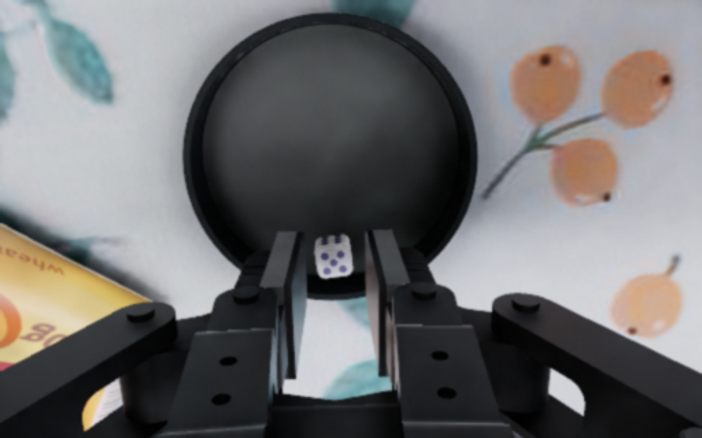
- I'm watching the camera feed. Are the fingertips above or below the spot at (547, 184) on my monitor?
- below
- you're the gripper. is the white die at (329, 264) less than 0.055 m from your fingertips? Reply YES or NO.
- YES
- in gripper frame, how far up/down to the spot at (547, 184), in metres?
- up: 0.013 m
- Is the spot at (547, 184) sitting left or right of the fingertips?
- right
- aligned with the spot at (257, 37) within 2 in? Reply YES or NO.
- NO
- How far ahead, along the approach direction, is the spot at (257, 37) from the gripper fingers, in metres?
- 0.024 m
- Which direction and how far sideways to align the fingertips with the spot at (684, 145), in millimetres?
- right: 109 mm
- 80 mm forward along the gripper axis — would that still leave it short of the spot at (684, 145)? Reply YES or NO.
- NO
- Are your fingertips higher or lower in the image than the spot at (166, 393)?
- higher
